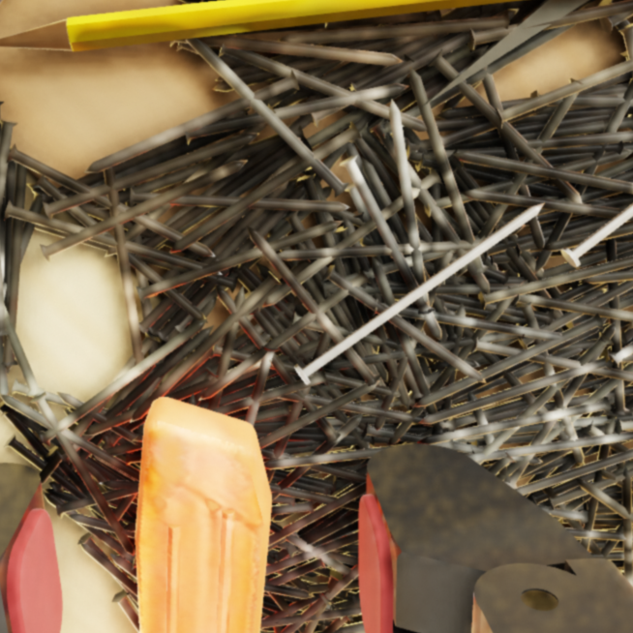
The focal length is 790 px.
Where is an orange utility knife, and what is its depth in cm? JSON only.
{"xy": [188, 555], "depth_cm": 18.5}
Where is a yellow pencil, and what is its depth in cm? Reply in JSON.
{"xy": [346, 2], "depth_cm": 15.9}
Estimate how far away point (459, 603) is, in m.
0.149
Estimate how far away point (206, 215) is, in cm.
18.1
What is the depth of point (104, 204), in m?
0.176
